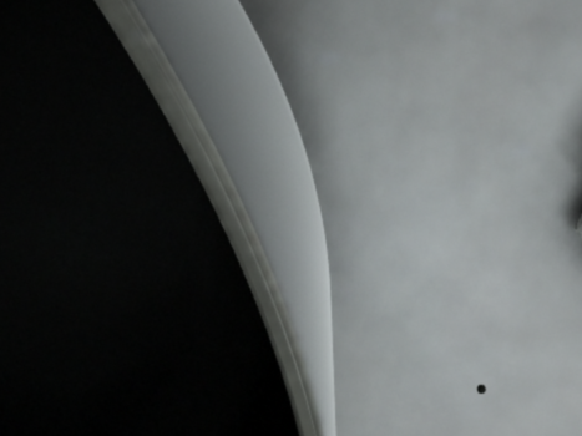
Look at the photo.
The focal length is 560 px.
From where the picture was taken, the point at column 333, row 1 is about 13.8 centimeters away.
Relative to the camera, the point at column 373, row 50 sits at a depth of 14.1 centimeters.
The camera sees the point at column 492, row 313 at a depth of 16.2 centimeters.
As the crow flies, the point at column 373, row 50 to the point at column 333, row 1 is 1.5 centimeters.
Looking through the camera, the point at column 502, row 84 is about 14.2 centimeters away.
